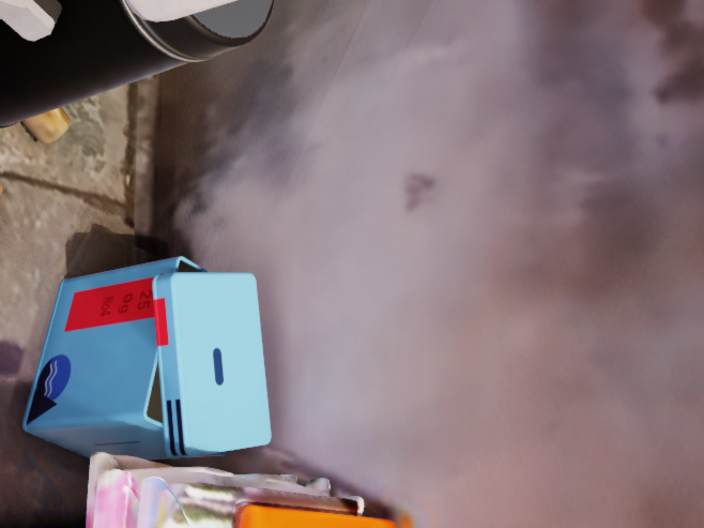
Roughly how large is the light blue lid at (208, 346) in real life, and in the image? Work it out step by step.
Actual size ≈ 11.4 cm
Edge pixels: (201, 272), (219, 451)
Apparent size = √((219 − 201)² + (451 − 272)²) = 180 px
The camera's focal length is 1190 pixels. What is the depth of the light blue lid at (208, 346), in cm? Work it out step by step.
Distance = focal length × actual size / apparent size = 1190 × 11.4 / 180 = 75.4 cm
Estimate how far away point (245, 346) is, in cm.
79.6
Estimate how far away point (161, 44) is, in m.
0.52
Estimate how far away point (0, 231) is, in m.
0.84
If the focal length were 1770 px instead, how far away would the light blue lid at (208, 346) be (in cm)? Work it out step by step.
Distance = focal length × actual size / apparent size = 1770 × 11.4 / 180 = 112.1 cm
